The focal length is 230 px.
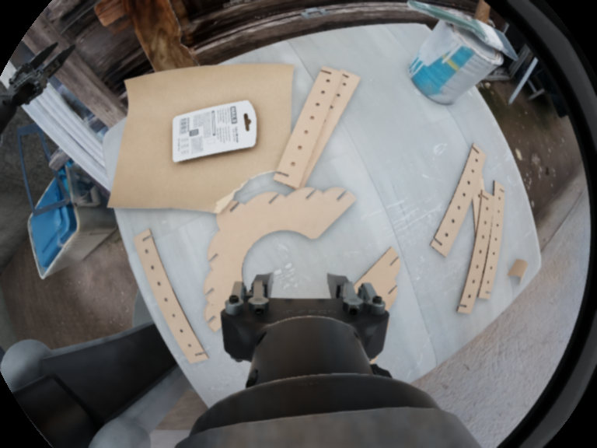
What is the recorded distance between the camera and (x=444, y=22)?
0.175 metres

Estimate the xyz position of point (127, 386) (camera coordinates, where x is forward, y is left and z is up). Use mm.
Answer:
(245, 296, -281)

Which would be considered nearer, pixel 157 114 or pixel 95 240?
pixel 157 114

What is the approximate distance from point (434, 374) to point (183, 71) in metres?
0.943

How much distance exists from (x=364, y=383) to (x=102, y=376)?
1.510ft

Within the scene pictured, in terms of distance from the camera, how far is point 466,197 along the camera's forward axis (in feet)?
0.933

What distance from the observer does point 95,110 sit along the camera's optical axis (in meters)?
0.400

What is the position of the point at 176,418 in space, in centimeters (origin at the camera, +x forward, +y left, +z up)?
(64.9, 54.1, -86.0)

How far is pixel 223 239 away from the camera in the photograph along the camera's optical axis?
0.898ft

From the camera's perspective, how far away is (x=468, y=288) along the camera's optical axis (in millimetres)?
277

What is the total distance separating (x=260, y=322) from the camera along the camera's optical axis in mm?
104

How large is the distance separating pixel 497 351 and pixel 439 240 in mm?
555

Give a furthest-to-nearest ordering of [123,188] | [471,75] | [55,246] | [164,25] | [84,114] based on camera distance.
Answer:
[55,246]
[84,114]
[164,25]
[123,188]
[471,75]

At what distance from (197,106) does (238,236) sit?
0.663ft

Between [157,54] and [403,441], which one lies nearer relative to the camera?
[403,441]

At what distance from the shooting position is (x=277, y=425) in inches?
0.96

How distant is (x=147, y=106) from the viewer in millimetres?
281
